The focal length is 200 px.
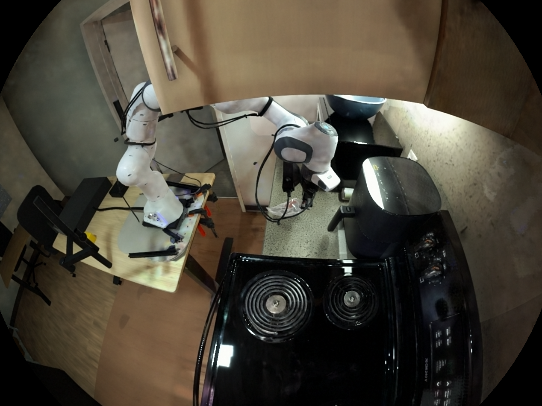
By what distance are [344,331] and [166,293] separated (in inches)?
60.34

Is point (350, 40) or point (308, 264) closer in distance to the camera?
point (350, 40)

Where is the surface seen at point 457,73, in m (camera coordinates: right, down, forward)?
(0.285, -0.198, 0.163)

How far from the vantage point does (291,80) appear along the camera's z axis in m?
0.22

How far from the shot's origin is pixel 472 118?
0.677ft

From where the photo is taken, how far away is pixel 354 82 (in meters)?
0.22

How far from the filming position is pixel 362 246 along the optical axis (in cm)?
60.8

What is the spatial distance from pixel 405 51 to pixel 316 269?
62.0 cm

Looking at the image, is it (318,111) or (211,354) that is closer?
(211,354)

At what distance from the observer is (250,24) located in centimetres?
16.2

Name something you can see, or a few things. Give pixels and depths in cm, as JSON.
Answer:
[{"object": "black oven", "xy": [205, 330], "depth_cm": 56.1}]

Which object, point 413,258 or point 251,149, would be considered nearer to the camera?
point 413,258

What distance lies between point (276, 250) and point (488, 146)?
76.4 centimetres

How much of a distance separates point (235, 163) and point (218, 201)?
711mm

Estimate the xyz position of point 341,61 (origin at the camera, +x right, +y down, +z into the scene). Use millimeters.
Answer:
(89, -178, 198)

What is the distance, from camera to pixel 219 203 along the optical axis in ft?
6.78

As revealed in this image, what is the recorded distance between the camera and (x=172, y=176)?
3.702 ft

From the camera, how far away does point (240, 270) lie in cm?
64.0
